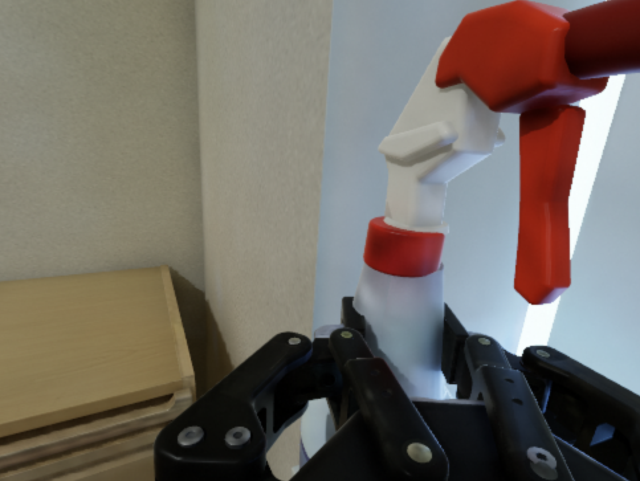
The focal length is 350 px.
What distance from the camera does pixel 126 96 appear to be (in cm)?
87.3

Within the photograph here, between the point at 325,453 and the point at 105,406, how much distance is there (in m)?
0.56

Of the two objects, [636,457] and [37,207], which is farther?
[37,207]

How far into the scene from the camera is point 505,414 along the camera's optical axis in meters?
0.08

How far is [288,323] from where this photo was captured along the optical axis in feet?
1.23

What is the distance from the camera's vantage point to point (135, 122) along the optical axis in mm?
894

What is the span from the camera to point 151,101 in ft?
2.94

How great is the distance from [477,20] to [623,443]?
0.13 m

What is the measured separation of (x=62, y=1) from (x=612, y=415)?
1077 millimetres

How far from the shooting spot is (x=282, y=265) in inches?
15.04

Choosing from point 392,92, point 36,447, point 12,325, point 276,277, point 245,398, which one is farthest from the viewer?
point 12,325

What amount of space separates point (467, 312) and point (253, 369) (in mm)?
361

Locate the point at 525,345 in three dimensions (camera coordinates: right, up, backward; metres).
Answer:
(0.294, -0.149, -0.475)

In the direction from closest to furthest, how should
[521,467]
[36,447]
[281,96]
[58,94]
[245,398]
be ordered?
1. [521,467]
2. [245,398]
3. [281,96]
4. [36,447]
5. [58,94]

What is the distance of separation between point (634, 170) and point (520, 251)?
41.8 centimetres

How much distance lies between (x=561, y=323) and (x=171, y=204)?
917mm

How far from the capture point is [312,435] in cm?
15.4

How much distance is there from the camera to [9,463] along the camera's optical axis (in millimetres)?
453

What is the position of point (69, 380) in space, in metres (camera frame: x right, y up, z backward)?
(-0.368, -0.209, -0.533)

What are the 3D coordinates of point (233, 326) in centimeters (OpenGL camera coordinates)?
(-16.7, -17.2, -69.7)

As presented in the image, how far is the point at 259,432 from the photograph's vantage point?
77 millimetres

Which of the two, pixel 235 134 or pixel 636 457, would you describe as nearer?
pixel 636 457

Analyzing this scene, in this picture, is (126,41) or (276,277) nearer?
(276,277)
